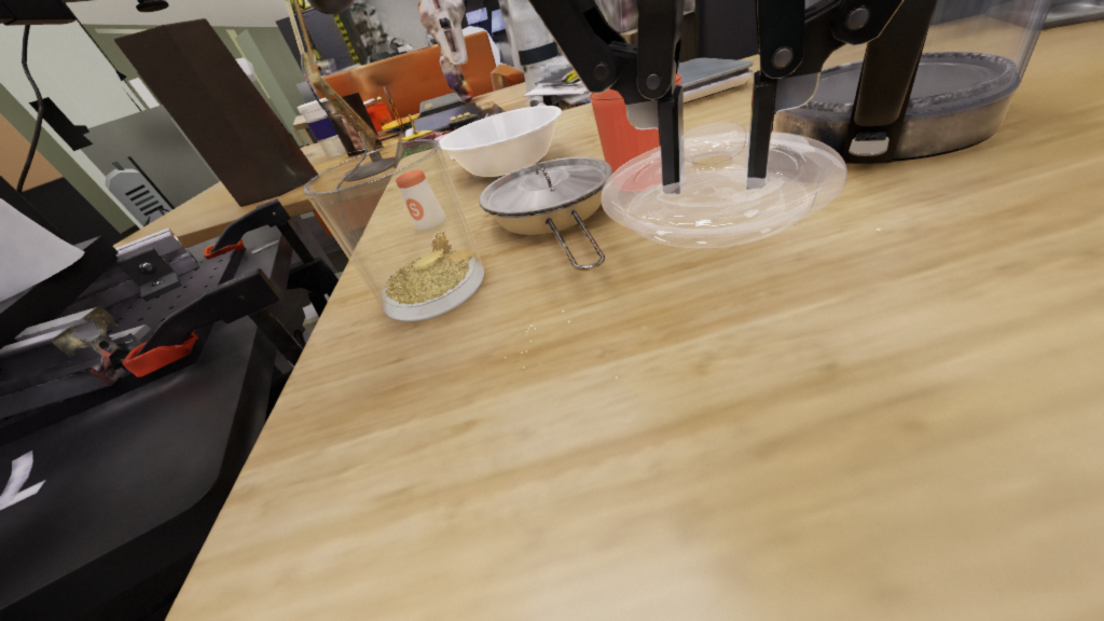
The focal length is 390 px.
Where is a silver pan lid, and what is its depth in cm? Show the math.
Pixel: (554, 190)
Edges: (478, 203), (612, 169)
Apparent size = √((612 − 478)² + (203 − 169)²) = 138 px
True size ≈ 11.9 cm
Distance from the camera = focal length × true size ÷ apparent size = 390 × 11.9 ÷ 138 = 33.6 cm
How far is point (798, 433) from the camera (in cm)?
15.3
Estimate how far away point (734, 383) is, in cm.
17.7
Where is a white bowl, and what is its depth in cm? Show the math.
Pixel: (494, 143)
Edges: (454, 159), (555, 126)
Apparent size = √((555 − 454)² + (159 − 126)²) = 106 px
True size ≈ 12.4 cm
Distance from the camera = focal length × true size ÷ apparent size = 390 × 12.4 ÷ 106 = 45.6 cm
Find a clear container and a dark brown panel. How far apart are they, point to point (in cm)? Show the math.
Clear container: pixel (419, 205), depth ≈ 23.1 cm
Dark brown panel: pixel (244, 147), depth ≈ 96.4 cm
Difference across the image ≈ 75.7 cm
Depth difference = 96.4 − 23.1 = 73.3 cm
Distance = √(difference across the image² + depth difference²) = √(75.7² + 73.3²) = 105.4 cm
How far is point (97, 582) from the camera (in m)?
0.182
